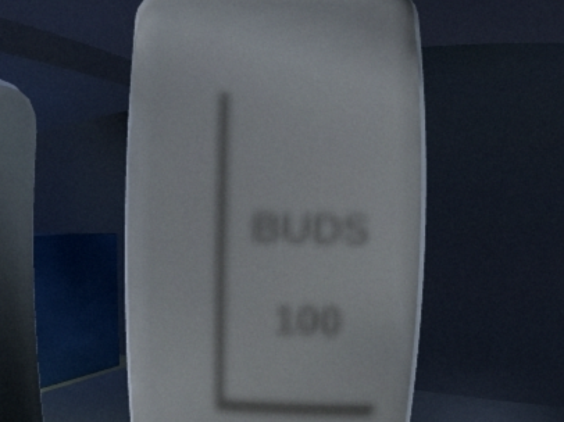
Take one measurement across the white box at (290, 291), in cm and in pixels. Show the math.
Physical size ~ 6.8 cm
Opposite edges: (125, 291), (422, 291)
Apparent size = 422 - 125 = 297 px
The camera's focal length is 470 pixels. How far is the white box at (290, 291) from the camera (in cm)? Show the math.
Depth = focal length * physical size / apparent size = 470 * 6.8 / 297 = 10.8 cm
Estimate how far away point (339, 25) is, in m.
0.095
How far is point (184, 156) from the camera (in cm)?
10.2
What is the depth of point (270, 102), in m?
0.099
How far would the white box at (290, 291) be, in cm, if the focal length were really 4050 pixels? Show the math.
Depth = focal length * physical size / apparent size = 4050 * 6.8 / 297 = 92.7 cm
